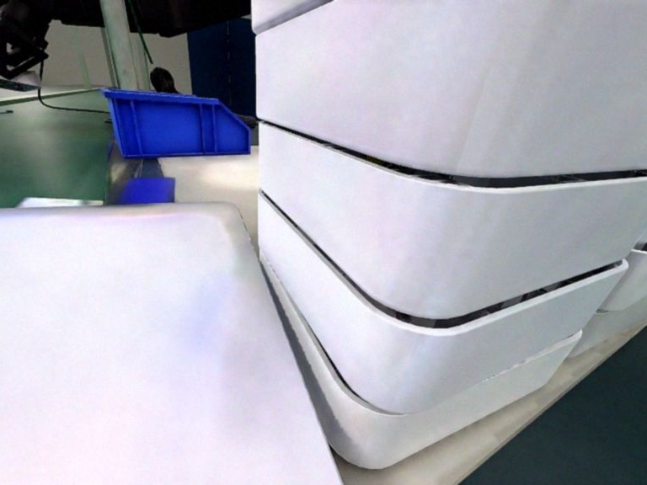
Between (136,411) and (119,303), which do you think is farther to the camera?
(119,303)

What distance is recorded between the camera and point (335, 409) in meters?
0.071

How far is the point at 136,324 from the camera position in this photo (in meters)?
0.080

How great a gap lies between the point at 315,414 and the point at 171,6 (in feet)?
3.206

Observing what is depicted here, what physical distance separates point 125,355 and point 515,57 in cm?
9.7

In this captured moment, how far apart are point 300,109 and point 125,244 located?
0.101m

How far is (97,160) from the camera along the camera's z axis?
11.72 inches

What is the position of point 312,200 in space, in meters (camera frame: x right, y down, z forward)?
(-0.003, -0.010, 0.070)

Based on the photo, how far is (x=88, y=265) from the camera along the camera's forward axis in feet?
0.333

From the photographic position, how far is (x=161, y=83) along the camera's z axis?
63.8 centimetres

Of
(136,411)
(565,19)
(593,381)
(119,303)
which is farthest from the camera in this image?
(593,381)

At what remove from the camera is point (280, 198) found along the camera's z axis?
0.294 ft

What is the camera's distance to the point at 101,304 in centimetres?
8.5

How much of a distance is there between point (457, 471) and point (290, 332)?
5.9 centimetres

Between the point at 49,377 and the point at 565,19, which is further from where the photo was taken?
the point at 49,377

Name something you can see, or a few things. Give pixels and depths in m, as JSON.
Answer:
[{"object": "blue screw tray", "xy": [200, 134], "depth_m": 0.372}]

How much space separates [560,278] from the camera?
0.068 meters

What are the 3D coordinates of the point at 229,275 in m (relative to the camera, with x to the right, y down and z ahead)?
(-0.037, 0.013, 0.107)
